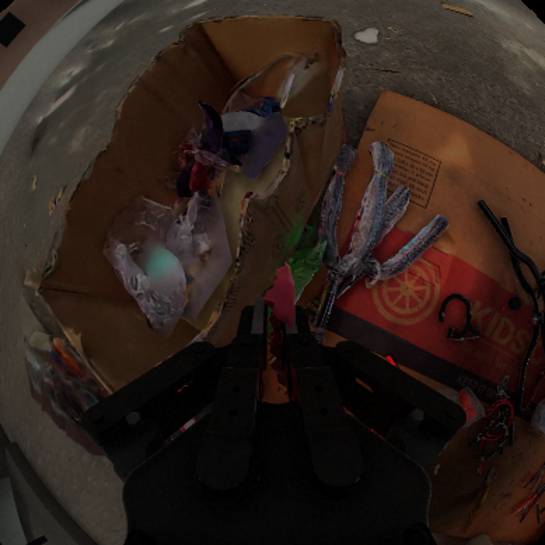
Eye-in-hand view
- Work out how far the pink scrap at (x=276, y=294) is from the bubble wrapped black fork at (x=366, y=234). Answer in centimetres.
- Around 45.8 cm, point to point.
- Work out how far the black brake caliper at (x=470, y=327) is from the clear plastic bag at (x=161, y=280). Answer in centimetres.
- Around 67.5 cm, point to point.
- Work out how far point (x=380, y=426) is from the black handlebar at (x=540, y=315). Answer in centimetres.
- Around 68.0 cm, point to point.
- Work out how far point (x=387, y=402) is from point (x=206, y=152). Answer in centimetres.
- Around 54.9 cm, point to point.
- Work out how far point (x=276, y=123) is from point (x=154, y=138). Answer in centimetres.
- Around 26.2 cm, point to point.
